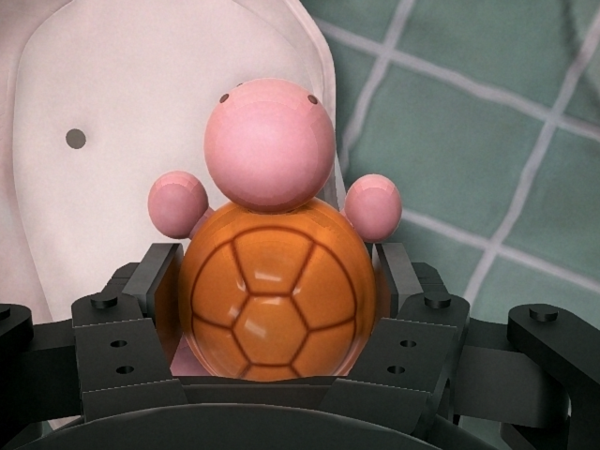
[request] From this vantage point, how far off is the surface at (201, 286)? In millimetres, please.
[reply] 171 millimetres
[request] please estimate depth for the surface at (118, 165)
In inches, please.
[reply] 8.6 inches
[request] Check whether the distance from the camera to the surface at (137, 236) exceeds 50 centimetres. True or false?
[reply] False
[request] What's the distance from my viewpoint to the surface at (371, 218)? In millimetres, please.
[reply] 177 millimetres
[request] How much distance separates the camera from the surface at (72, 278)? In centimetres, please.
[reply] 22.9 centimetres
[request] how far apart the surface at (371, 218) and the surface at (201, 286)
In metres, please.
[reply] 0.041 metres
